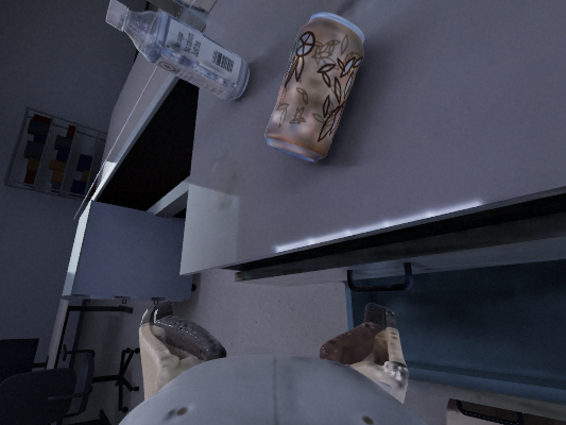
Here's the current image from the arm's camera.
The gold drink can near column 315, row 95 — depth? 24.9 centimeters
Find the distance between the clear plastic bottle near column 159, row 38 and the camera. 37.7 centimeters
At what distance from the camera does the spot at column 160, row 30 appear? 37.8 centimeters
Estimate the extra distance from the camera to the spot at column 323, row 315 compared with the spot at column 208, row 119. 79.0 centimeters
